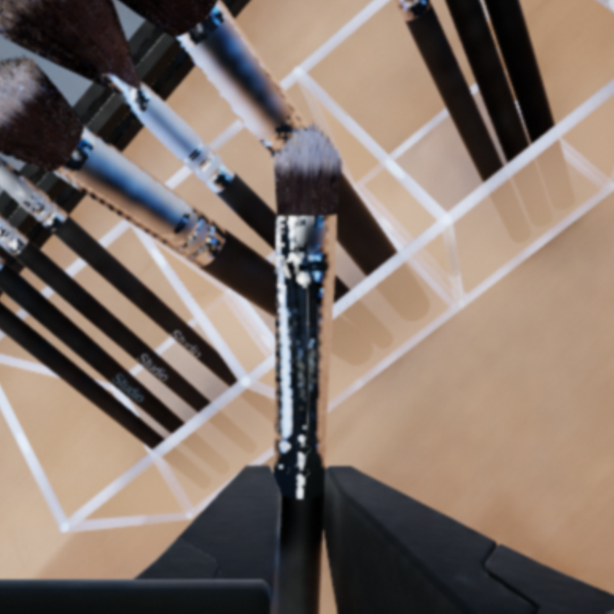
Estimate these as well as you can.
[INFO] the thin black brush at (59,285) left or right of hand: Left.
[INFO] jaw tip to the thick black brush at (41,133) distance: 94 mm.
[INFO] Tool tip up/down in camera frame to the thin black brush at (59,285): Up.
